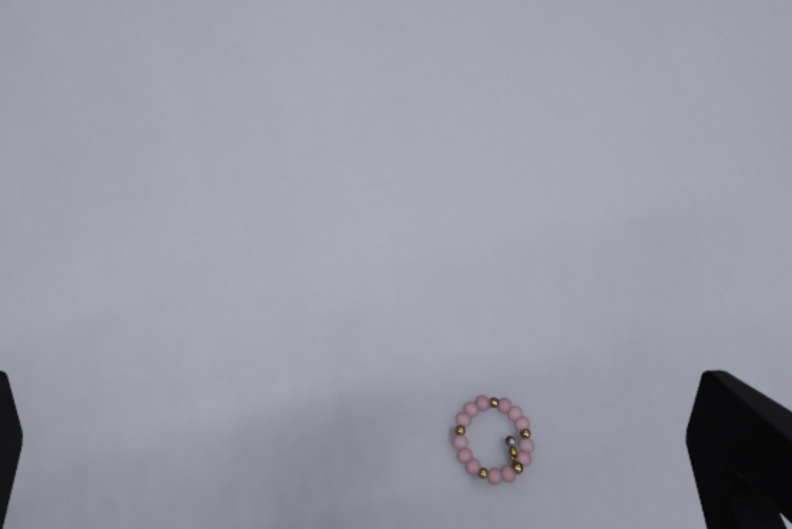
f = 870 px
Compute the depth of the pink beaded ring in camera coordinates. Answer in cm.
26.2 cm or so.

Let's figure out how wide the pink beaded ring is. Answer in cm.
About 2.4 cm across.

